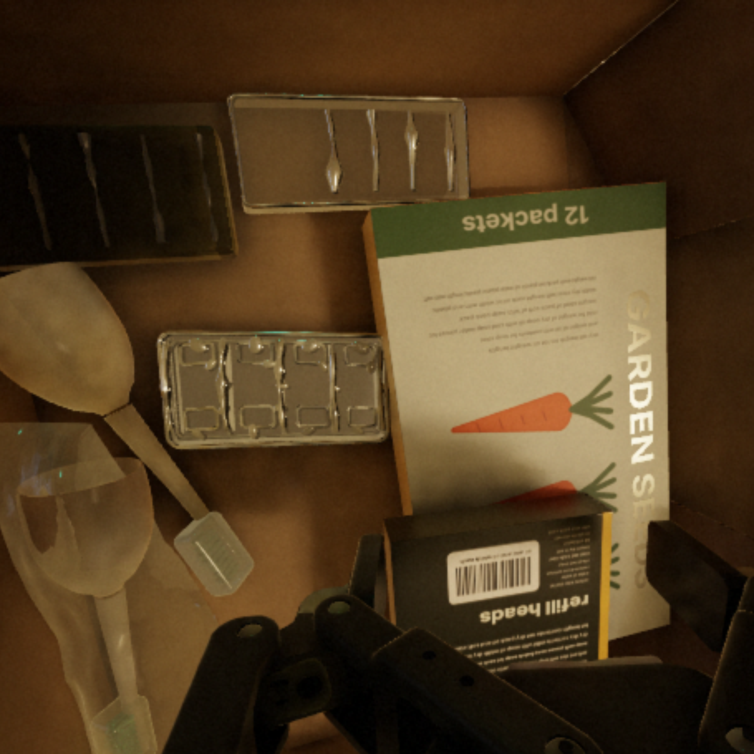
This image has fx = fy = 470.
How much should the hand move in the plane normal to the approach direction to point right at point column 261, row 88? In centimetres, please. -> Left: 8.5 cm, up: 15.3 cm.
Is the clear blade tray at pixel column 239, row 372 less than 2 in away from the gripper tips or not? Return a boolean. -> False
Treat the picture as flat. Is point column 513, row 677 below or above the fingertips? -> Below.
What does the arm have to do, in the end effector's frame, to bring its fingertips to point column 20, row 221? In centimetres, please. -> Left: 15.5 cm, up: 10.5 cm, forward: 0.6 cm.
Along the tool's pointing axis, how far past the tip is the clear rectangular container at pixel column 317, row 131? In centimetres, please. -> 3.3 cm.
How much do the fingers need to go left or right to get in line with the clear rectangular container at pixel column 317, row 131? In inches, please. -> Left: 2.6 in.
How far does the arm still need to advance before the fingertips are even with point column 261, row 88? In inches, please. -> 1.2 in.
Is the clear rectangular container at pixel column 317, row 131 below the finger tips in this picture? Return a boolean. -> False.
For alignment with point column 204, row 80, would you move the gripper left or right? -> Left.
